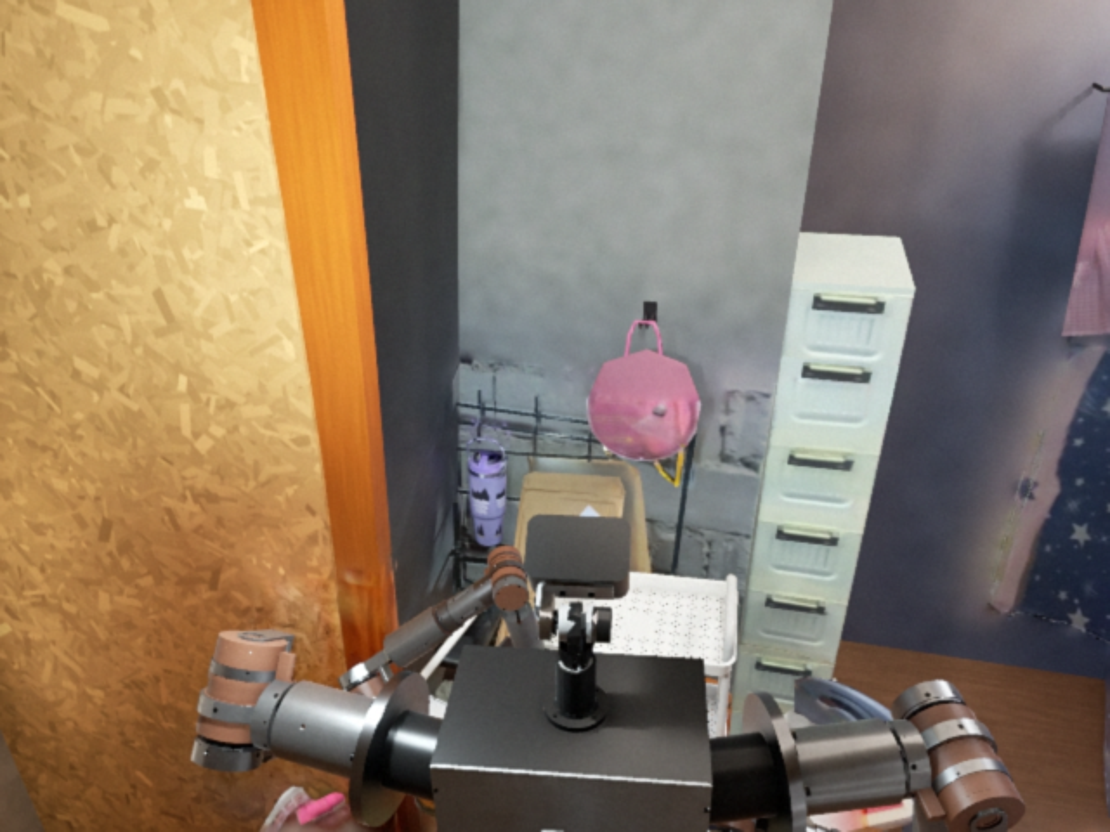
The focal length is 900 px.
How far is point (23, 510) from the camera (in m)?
1.730
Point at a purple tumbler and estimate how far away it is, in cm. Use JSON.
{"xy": [486, 526], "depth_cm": 210.2}
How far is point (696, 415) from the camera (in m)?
1.862
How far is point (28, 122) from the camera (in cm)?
134.5
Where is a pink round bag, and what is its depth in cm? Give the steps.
Position in the image: (630, 399)
Edge pixels: (601, 369), (696, 420)
Size in the image = √((696 - 601)² + (420 - 369)²) = 108 px
Physical size ≈ 22.7 cm
Distance = focal length × physical size / size in the image = 900 × 22.7 / 108 = 189.2 cm
